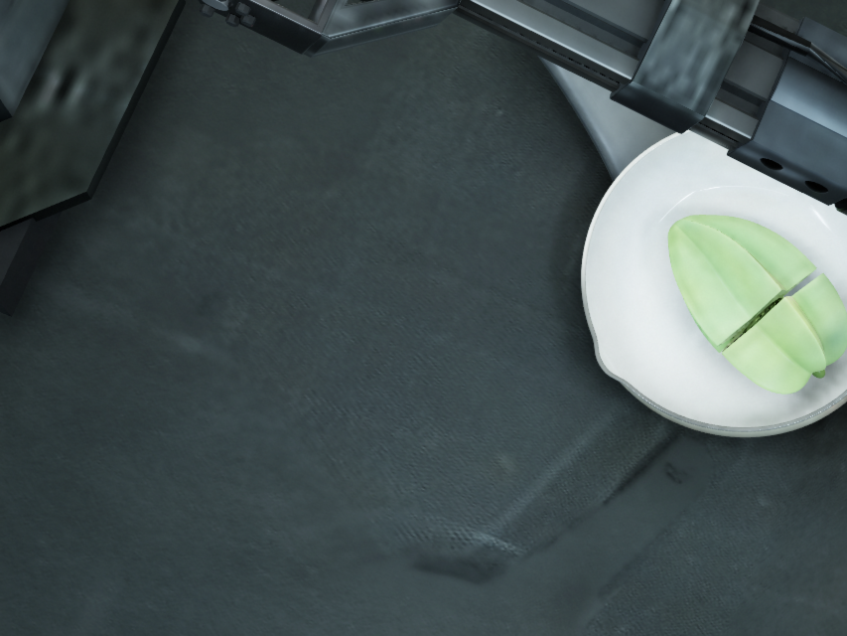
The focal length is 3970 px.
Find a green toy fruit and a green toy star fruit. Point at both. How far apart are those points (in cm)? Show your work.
Green toy fruit: pixel (720, 291), depth ~ 144.0 cm
Green toy star fruit: pixel (792, 331), depth ~ 143.1 cm
Gap in the image plane ~ 2.9 cm
Depth gap = 144.0 - 143.1 = 0.9 cm
Total distance = sqrt(gap in the image plane**2 + depth gap**2) = sqrt(2.9**2 + 0.9**2) = 3.0 cm
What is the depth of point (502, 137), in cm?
150.9
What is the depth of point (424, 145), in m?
1.512
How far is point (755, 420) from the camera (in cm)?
145.6
